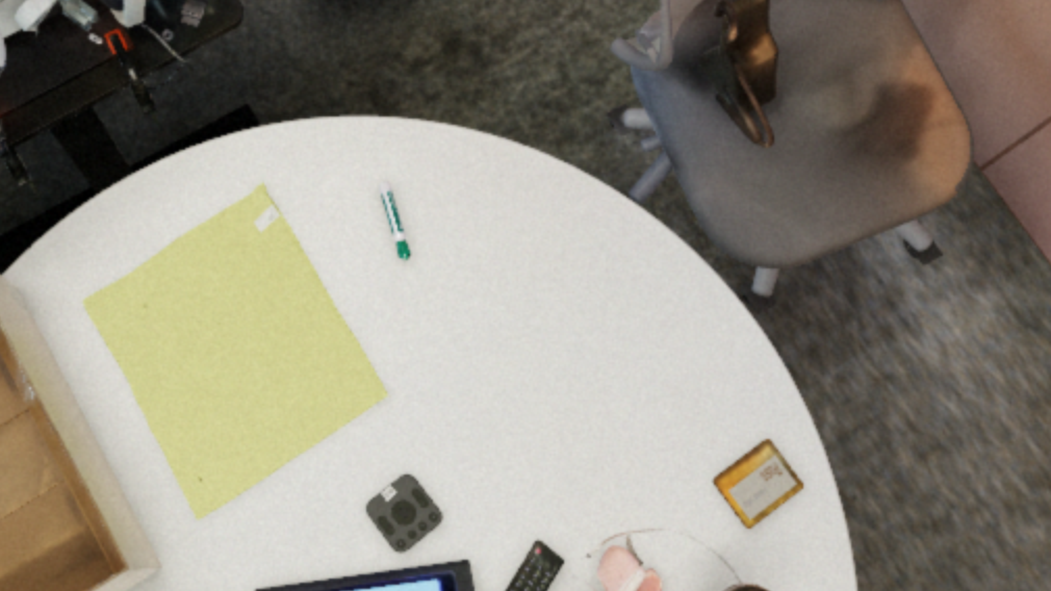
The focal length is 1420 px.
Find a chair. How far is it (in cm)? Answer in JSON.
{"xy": [848, 127], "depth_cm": 236.6}
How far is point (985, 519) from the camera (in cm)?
262.6
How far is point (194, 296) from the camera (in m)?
2.077
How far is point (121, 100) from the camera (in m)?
2.949
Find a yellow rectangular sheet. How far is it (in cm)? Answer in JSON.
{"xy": [238, 313], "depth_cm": 206.6}
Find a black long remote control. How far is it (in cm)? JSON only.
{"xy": [535, 573], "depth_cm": 192.5}
